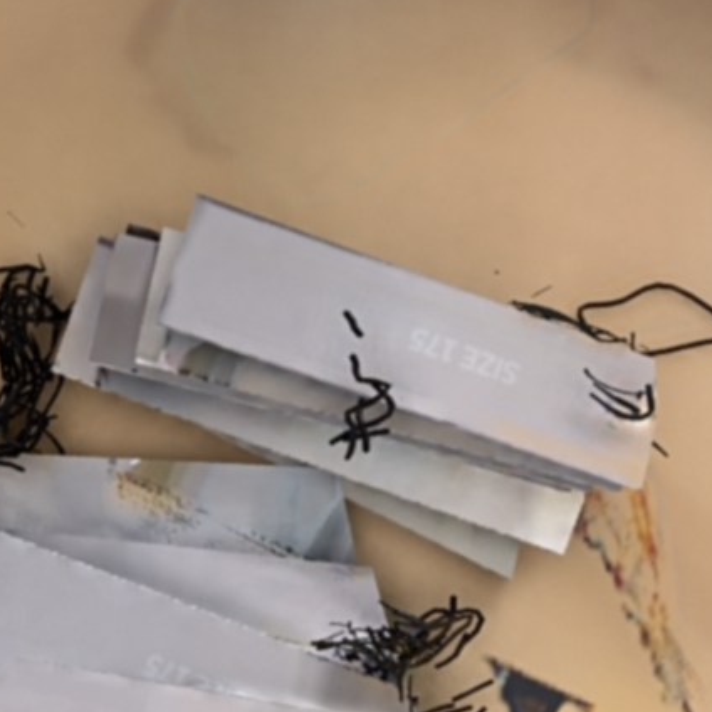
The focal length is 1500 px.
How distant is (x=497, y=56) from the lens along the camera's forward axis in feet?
1.59

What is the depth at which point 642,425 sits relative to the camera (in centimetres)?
39.2

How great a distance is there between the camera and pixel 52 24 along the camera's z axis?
463 mm

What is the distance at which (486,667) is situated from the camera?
0.45 m

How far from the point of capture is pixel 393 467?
425mm

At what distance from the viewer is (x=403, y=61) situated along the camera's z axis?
0.48 meters

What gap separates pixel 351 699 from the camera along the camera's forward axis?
0.41 metres

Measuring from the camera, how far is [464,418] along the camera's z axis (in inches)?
15.33

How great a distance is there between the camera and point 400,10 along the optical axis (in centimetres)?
48.2
